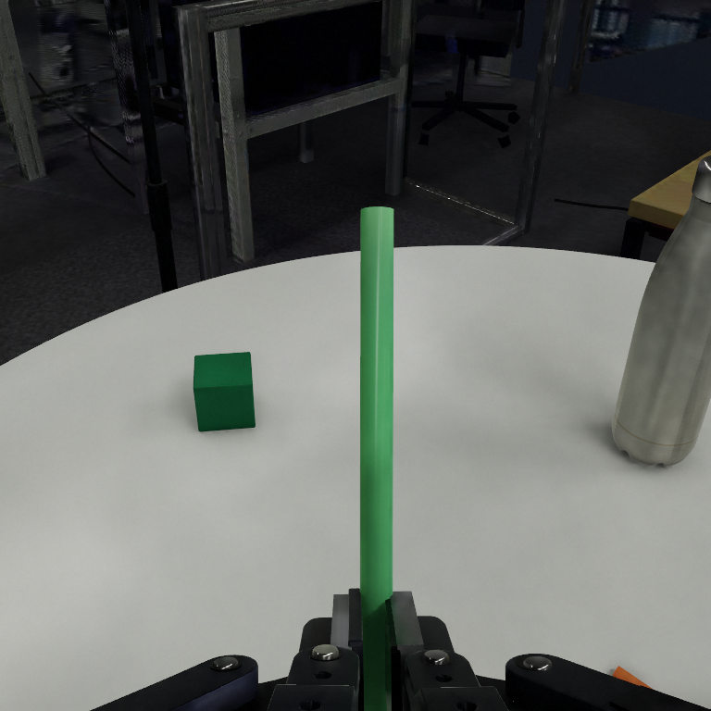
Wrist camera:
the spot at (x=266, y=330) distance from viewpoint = 80.0 centimetres
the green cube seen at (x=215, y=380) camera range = 64.2 centimetres
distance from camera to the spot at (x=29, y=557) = 54.4 centimetres
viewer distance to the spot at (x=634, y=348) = 60.1 centimetres
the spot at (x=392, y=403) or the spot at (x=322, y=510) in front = the spot at (x=392, y=403)
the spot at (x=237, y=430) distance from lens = 66.5 centimetres
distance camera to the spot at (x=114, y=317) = 81.5 centimetres
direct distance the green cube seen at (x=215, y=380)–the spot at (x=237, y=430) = 5.2 centimetres
